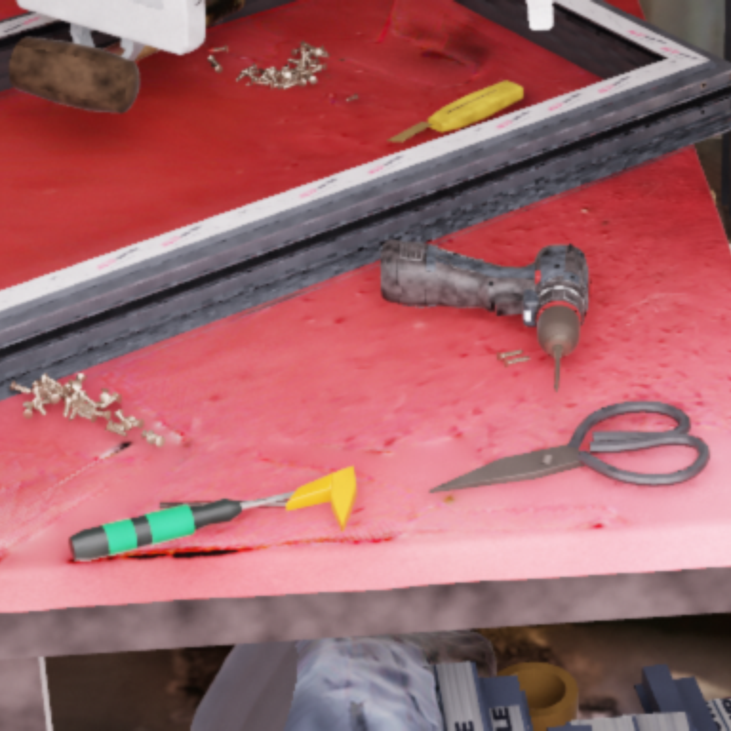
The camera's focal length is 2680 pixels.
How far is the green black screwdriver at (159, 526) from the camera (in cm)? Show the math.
Actual span ≈ 18.2 cm
Opposite edges: (70, 549), (292, 493)
Span in pixels = sqrt((292 - 70)^2 + (549 - 493)^2) = 229 px
Distance = focal length * actual span / span in pixels = 2680 * 18.2 / 229 = 213.0 cm
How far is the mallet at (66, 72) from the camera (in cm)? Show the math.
Actual span ≈ 12.7 cm
Opposite edges: (9, 68), (138, 78)
Span in pixels = sqrt((138 - 9)^2 + (78 - 68)^2) = 129 px
Distance = focal length * actual span / span in pixels = 2680 * 12.7 / 129 = 263.8 cm
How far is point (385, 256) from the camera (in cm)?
233.3
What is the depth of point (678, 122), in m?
2.62
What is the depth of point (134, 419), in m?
2.19
